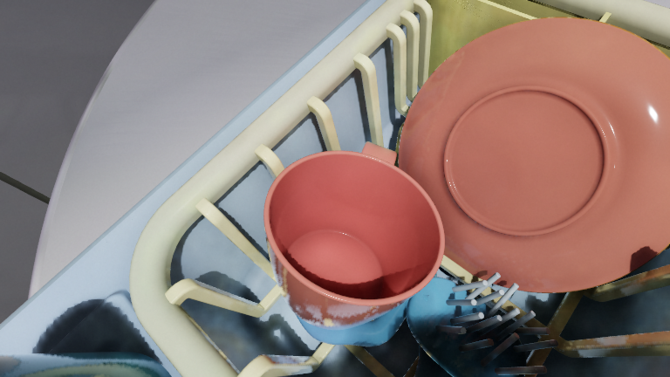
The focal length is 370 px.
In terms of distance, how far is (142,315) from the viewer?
9.5cm

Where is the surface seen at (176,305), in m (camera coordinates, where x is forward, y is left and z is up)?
(0.099, 0.043, -0.031)

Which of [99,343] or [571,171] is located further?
[571,171]

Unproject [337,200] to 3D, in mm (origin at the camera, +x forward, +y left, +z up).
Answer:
(148, -1, -5)

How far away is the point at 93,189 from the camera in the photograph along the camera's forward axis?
0.25m

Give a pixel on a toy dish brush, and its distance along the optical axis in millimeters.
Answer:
(439, 317), 132 millimeters

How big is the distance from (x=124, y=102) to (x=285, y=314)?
230 millimetres

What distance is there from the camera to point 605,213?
11.6 cm

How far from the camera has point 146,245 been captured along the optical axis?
104 millimetres

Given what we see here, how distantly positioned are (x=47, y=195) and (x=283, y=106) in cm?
74.6

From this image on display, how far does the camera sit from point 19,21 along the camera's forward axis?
52.1 cm

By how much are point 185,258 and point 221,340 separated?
29 mm

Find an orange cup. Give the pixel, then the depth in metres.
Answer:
[333, 273], 0.145 metres

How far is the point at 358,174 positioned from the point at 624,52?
9.1 centimetres

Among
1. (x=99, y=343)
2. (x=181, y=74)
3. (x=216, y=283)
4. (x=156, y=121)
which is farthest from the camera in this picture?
(x=181, y=74)

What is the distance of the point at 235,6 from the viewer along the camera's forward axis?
1.066ft

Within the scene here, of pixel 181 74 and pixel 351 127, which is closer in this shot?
pixel 351 127

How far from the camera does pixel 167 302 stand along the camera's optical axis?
9.7cm

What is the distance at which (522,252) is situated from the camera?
0.13m
